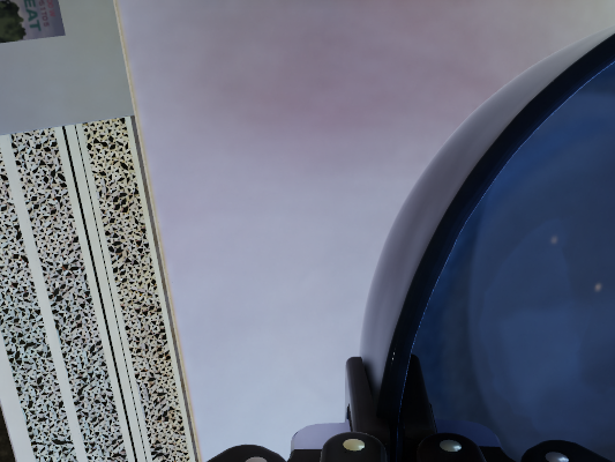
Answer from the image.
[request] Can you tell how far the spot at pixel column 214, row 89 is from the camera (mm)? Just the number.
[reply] 282
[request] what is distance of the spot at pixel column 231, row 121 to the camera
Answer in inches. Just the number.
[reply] 11.3
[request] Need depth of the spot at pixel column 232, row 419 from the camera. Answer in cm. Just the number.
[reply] 32.2
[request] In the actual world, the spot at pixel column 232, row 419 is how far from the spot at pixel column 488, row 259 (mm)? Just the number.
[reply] 162
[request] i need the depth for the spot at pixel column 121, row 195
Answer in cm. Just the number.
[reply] 45.4
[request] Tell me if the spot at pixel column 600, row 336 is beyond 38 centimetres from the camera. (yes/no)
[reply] no
